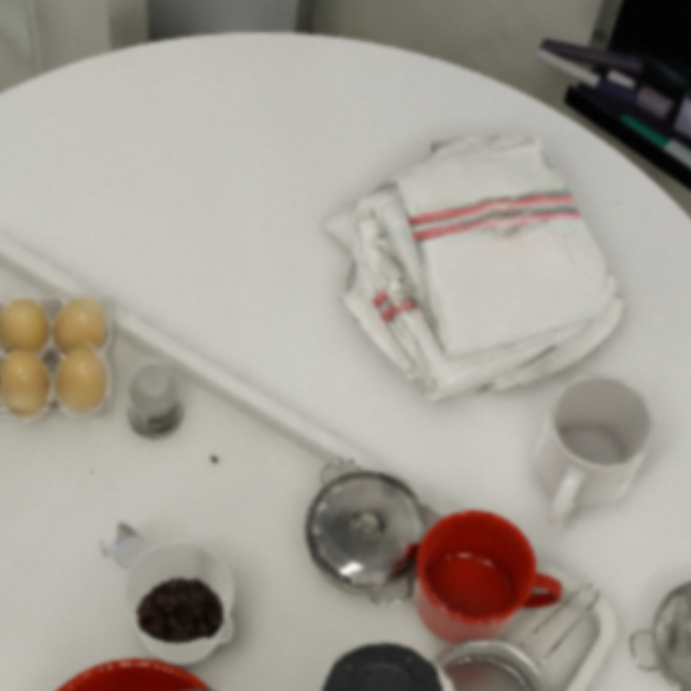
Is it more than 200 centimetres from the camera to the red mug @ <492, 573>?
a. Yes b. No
b.
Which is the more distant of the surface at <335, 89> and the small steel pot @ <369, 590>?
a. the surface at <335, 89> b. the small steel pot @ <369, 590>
a.
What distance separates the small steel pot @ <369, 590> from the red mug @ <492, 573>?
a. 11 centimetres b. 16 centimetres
a.
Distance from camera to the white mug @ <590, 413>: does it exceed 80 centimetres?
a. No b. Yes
b.
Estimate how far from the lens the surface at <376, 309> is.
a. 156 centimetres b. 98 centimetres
a.
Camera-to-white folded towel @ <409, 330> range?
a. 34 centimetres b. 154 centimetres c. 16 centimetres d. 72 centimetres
b.
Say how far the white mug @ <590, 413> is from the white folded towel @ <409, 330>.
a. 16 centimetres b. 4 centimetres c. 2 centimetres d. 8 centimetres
a.
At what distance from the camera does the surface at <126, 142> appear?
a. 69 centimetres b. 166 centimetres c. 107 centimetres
b.
